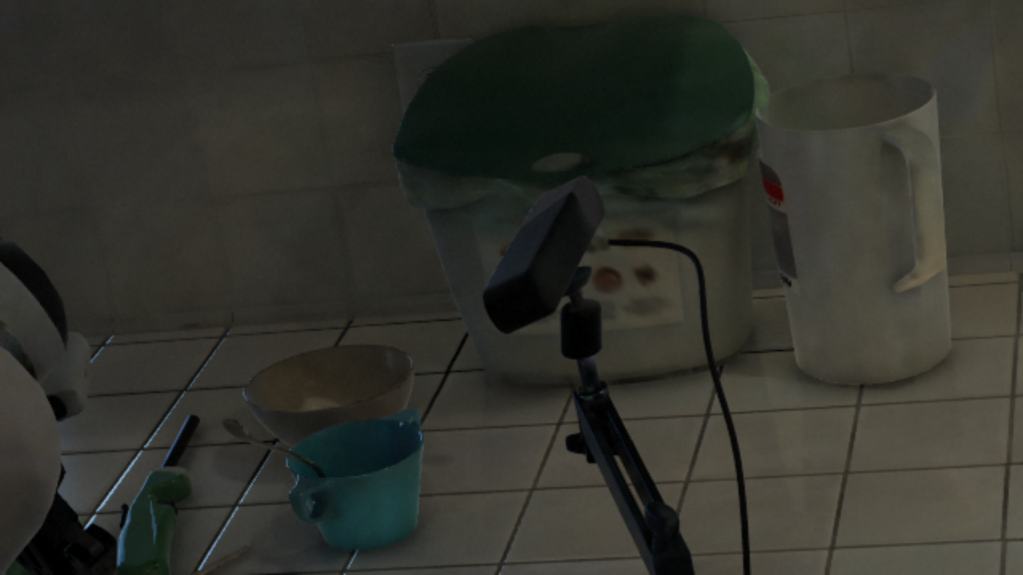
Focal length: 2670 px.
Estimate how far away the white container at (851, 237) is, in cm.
205.7
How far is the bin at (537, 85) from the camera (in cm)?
207.6
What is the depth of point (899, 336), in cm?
197.2
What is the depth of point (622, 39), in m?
2.077
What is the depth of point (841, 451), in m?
1.890
